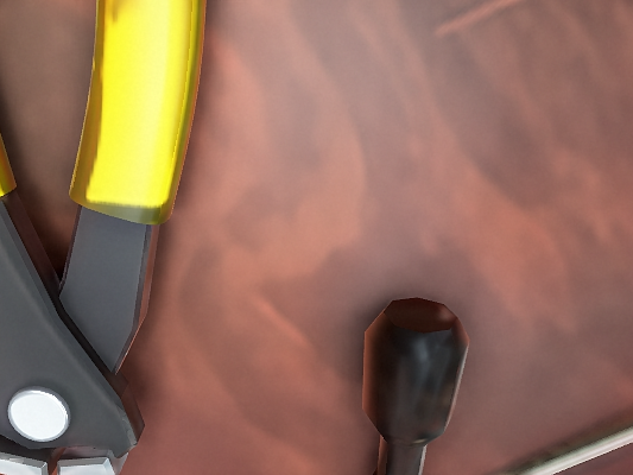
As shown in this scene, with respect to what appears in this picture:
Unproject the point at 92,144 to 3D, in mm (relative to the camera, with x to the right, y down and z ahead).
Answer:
(-33, -14, 121)

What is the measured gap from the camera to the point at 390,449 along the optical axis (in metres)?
0.142

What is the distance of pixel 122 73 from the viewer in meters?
0.116

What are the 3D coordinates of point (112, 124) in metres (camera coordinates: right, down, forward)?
(-0.030, -0.017, 0.119)

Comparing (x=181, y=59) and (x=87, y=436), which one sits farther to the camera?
(x=87, y=436)

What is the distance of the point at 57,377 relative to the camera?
0.135m

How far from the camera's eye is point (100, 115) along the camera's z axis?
119 millimetres

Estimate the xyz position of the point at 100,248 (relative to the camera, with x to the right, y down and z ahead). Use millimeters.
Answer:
(-35, 2, 130)

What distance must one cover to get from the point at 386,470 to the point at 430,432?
0.045ft

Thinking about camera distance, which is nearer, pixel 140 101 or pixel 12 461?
pixel 140 101

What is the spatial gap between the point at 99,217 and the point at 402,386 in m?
0.056

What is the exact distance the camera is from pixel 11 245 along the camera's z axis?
0.417ft

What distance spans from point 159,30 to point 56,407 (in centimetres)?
6.5

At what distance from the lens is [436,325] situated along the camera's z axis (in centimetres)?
13.2

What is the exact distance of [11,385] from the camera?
136 mm

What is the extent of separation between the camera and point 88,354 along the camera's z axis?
0.441ft

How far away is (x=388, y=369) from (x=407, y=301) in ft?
0.045

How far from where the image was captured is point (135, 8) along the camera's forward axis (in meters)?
0.113
